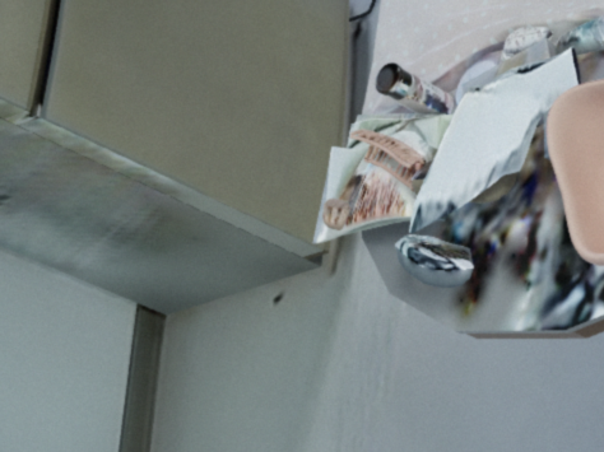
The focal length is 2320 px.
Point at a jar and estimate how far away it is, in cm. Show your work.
Pixel: (438, 99)
Edges: (419, 113), (434, 86)
Span in pixels = √((434 − 419)² + (113 − 86)²) = 31 px
Real span ≈ 4.0 cm
Depth = focal length × real span / span in pixels = 2320 × 4.0 / 31 = 299.4 cm
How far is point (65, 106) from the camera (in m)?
3.806
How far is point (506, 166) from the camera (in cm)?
280.3
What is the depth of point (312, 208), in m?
4.196
